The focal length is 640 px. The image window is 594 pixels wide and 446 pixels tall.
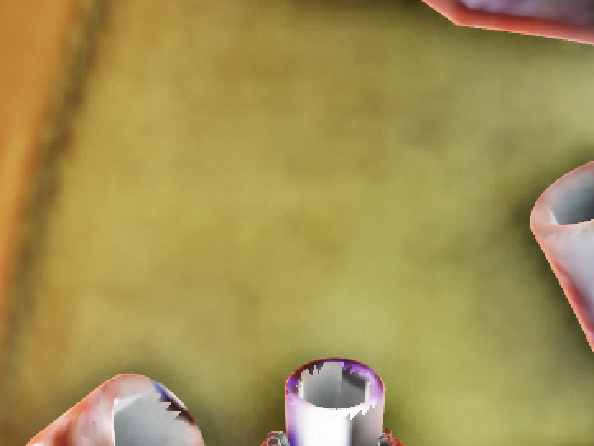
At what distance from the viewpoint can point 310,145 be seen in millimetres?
81

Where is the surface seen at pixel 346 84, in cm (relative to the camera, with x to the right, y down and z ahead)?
(0.6, -1.7, 7.8)

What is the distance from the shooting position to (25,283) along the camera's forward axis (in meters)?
0.095

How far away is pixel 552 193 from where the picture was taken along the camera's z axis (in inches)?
2.98

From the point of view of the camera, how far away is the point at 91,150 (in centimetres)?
8.5

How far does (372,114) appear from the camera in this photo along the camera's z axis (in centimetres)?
7.9

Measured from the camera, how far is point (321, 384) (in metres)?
0.092

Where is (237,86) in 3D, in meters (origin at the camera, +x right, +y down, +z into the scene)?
(-0.008, -0.017, 0.079)

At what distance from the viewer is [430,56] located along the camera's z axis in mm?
75

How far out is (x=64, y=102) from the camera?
0.270 feet

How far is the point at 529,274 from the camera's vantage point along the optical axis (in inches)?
3.31
